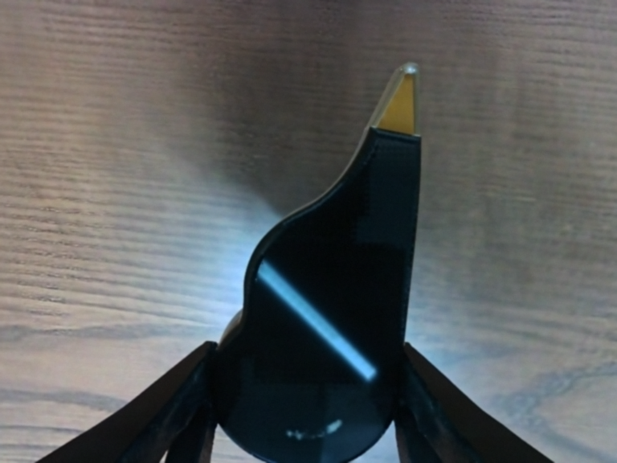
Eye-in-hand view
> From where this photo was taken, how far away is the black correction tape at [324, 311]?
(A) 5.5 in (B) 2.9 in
B
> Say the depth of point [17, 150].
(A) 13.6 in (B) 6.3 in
B
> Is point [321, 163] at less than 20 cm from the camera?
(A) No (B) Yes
B
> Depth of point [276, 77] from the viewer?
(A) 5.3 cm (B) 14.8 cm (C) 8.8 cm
B
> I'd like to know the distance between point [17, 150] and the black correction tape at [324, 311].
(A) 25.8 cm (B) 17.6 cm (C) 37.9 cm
B
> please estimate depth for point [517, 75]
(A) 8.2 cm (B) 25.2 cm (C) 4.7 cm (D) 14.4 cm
D
